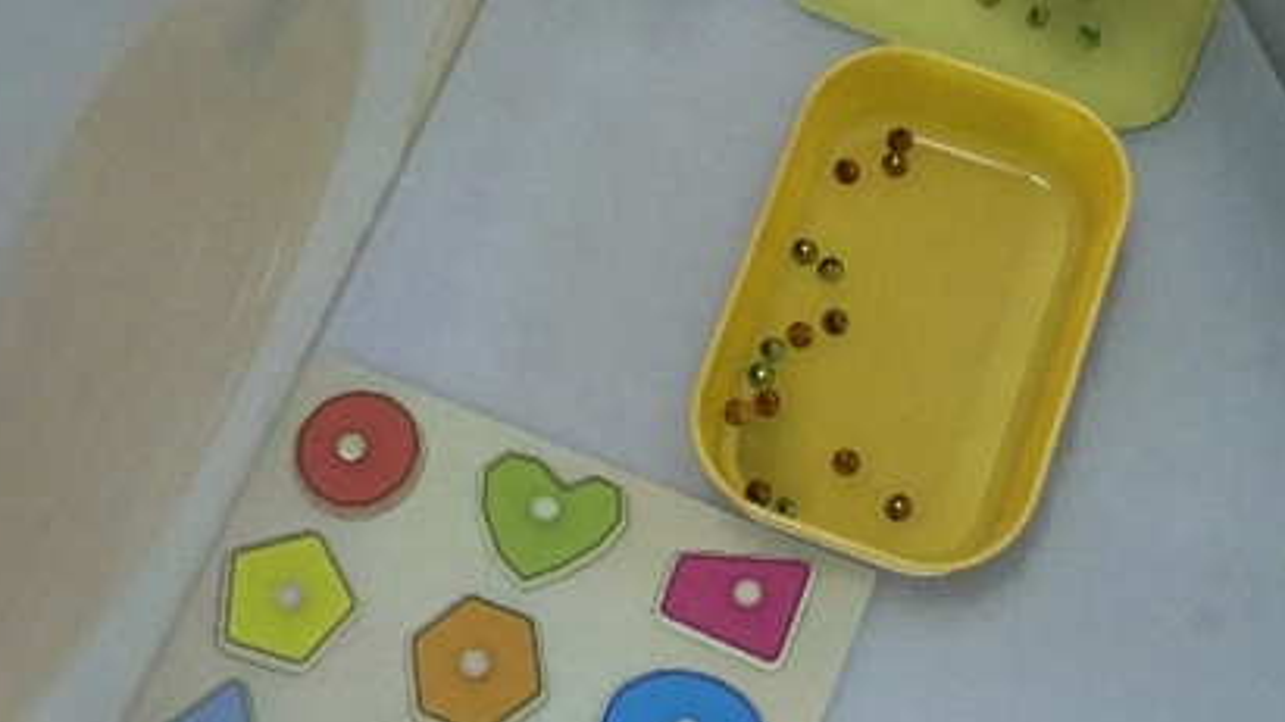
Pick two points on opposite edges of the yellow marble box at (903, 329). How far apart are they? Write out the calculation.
True size ≈ 23.0 cm
Endpoints: (831, 546), (990, 69)
Size in the image = sqrt((990 - 831)^2 + (546 - 69)^2) = 503 px
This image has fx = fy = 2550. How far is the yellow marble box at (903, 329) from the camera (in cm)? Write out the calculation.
Depth = focal length * true size / size in the image = 2550 * 23.0 / 503 = 116.6 cm
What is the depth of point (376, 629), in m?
1.124
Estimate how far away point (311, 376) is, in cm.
116.7
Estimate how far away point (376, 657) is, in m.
1.120
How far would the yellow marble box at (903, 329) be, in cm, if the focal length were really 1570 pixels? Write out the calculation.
Depth = focal length * true size / size in the image = 1570 * 23.0 / 503 = 71.8 cm
